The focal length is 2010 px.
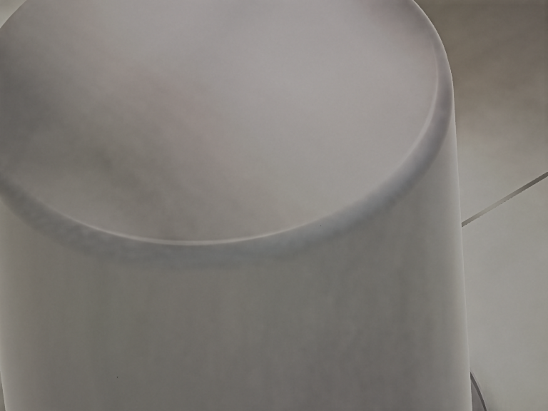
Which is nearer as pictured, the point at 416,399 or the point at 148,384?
the point at 148,384

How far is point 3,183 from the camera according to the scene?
0.734m

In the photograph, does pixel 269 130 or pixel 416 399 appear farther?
pixel 416 399

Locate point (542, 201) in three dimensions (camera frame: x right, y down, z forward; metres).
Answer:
(0.139, -0.002, 1.043)

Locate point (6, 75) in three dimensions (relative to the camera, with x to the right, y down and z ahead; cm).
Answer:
(-10.2, -5.0, 77.0)

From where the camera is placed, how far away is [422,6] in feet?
3.789

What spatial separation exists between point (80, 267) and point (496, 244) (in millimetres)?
353

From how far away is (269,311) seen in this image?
723mm

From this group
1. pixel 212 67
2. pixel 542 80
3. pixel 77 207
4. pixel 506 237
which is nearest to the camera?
pixel 77 207

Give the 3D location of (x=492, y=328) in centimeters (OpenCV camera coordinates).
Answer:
(10.7, 6.0, 98.6)

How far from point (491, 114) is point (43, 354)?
1.283ft

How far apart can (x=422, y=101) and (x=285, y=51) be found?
5.9cm

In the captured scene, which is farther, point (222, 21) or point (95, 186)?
point (222, 21)

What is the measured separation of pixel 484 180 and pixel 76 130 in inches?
14.16

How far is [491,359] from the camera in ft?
3.189

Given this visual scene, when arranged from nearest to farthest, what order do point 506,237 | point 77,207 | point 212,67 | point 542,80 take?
1. point 77,207
2. point 212,67
3. point 506,237
4. point 542,80

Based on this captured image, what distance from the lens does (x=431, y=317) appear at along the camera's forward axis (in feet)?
2.582

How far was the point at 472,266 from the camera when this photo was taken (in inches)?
39.94

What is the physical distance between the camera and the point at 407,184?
727 millimetres

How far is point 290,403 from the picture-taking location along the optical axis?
75.9 centimetres

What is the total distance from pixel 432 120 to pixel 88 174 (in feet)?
0.420

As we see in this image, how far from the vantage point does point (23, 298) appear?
764 millimetres

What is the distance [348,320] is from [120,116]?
0.114m
